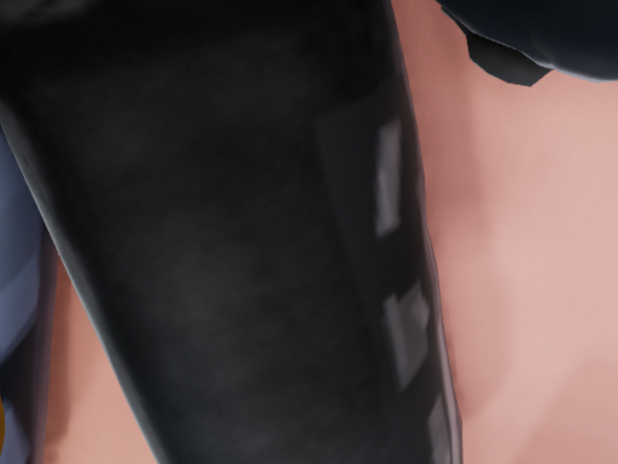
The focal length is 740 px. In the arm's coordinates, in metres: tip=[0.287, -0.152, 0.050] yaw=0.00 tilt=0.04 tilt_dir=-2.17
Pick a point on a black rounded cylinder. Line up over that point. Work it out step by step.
Black rounded cylinder: at (132, 58)
Spot straight below the gripper: (396, 144)
Error right in the picture ≈ -0.044 m
Error up in the picture ≈ 0.021 m
Picture right, in the arm's axes = (cos(yaw), sin(yaw)) = (cos(0.00), sin(0.00)) = (1.000, 0.000)
Picture up, in the arm's axes = (-sin(yaw), cos(yaw)) = (0.000, 1.000)
Move = error right * picture right + error up * picture up = -0.044 * (1.000, 0.000) + 0.021 * (0.000, 1.000) = (-0.044, 0.021) m
New position = tip + move = (0.287, -0.152) + (-0.044, 0.021) = (0.243, -0.131) m
Distance to move = sqrt((-0.044)^2 + 0.021^2) = 0.049 m
Lined up to begin with (within 0.02 m)? 0.049 >= 0.02, so no
